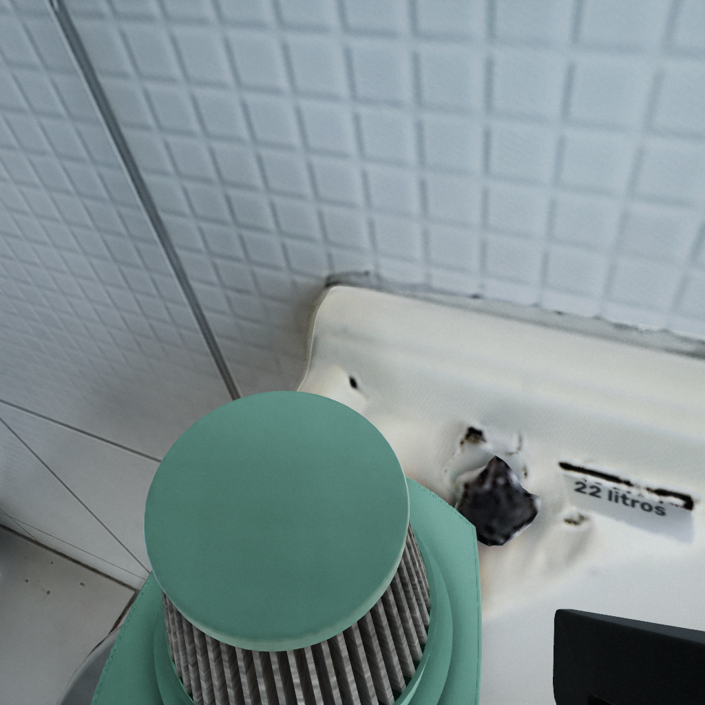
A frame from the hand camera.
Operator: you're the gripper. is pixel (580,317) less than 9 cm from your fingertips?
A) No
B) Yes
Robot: A) No
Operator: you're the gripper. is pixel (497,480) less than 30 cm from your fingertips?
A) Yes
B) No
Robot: A) Yes
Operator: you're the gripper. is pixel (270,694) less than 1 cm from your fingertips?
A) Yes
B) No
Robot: B) No
